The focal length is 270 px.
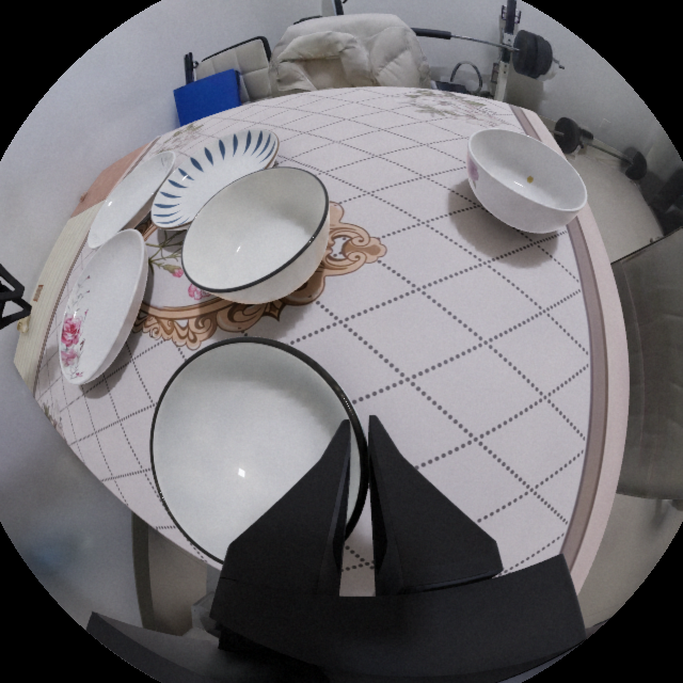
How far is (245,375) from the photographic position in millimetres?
151

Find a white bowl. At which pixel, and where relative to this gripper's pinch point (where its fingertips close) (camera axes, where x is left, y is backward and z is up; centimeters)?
(251, 237), offset (9.0, -11.0, 13.2)

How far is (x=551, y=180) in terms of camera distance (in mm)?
173

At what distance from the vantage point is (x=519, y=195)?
5.48 inches

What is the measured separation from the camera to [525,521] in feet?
0.418

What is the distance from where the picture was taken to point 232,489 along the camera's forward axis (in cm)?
14.1

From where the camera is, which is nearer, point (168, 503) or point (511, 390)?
point (168, 503)

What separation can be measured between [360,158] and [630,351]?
1.681 feet

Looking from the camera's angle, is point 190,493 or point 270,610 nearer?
point 270,610

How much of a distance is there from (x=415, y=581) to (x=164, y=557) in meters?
1.578

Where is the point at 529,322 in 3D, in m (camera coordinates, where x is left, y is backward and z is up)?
(-0.145, -0.169, 0.014)

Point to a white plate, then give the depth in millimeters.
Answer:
(86, 347), 238 millimeters

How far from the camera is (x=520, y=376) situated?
160 mm

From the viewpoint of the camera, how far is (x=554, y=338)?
161 mm

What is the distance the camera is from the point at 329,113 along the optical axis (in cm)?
29.8

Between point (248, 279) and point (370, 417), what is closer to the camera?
point (370, 417)

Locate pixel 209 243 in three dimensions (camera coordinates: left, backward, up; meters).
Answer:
(0.111, -0.196, 0.083)

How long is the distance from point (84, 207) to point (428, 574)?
0.956 metres

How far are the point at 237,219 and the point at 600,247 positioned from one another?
0.367 meters
